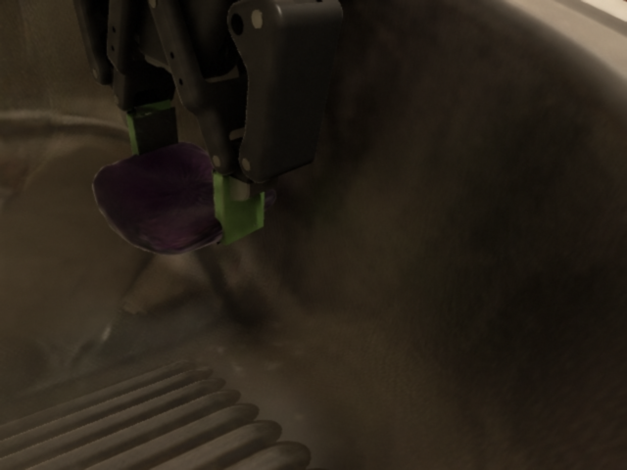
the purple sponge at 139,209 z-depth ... 19.7 centimeters
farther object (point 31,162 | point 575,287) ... point 31,162
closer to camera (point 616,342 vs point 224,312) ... point 616,342
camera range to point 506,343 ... 9.3 centimeters
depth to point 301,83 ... 13.5 centimeters
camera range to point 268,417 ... 14.0 centimeters
